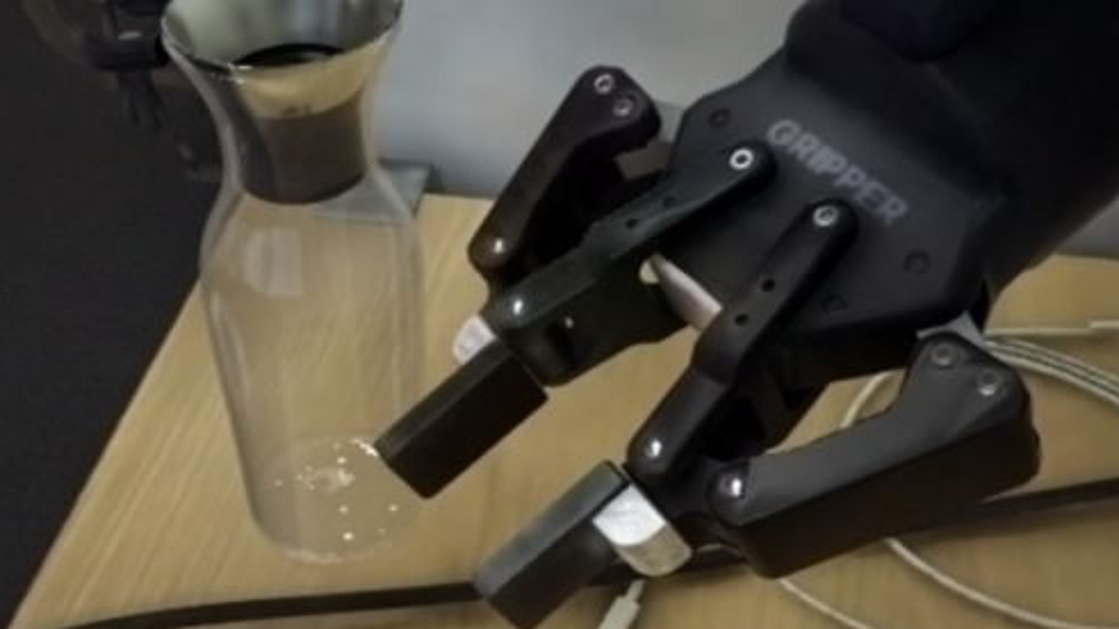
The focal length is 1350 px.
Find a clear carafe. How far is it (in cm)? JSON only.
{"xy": [356, 288], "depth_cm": 49.4}
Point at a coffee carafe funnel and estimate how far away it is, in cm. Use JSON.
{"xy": [244, 39], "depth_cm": 48.4}
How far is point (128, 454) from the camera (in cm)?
66.5
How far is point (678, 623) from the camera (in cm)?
57.6
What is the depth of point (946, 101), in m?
0.251
